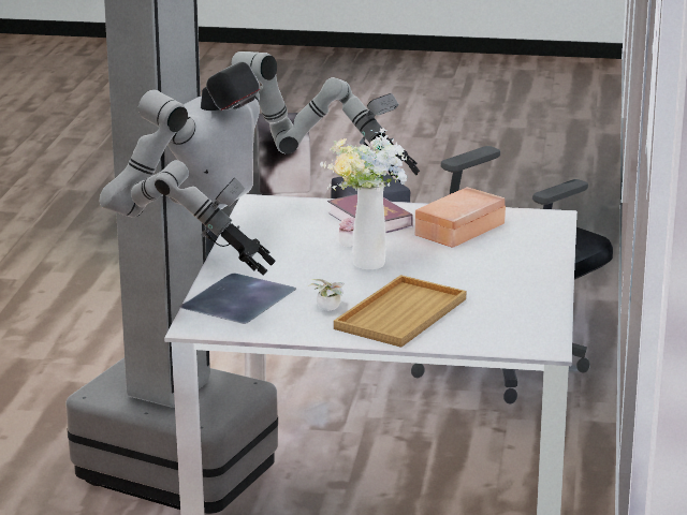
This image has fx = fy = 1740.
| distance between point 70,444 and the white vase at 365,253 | 1.10 m |
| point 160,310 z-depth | 4.91 m |
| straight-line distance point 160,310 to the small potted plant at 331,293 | 0.64 m |
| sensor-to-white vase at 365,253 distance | 4.75 m |
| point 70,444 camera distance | 5.14 m |
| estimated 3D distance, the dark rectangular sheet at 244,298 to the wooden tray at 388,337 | 0.46 m |
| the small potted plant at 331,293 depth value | 4.49 m |
